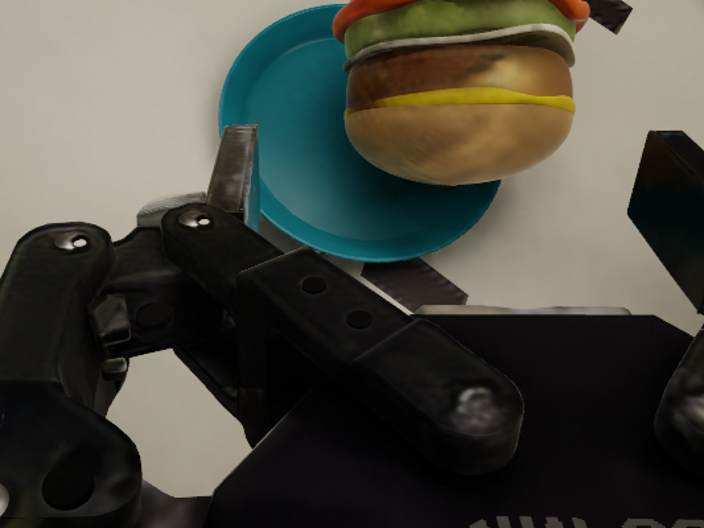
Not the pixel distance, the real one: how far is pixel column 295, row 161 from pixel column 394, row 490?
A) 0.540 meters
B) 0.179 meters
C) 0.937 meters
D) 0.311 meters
B) 0.179 meters
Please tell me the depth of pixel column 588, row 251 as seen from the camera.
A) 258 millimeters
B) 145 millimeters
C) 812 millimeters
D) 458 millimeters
A) 258 millimeters
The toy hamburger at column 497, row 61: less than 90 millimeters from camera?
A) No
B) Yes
A) No
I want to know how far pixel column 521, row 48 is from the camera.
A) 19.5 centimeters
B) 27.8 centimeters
A) 19.5 centimeters
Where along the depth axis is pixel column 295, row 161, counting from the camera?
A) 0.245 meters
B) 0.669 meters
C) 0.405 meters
A) 0.245 meters
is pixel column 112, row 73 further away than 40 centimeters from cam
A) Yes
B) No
B) No
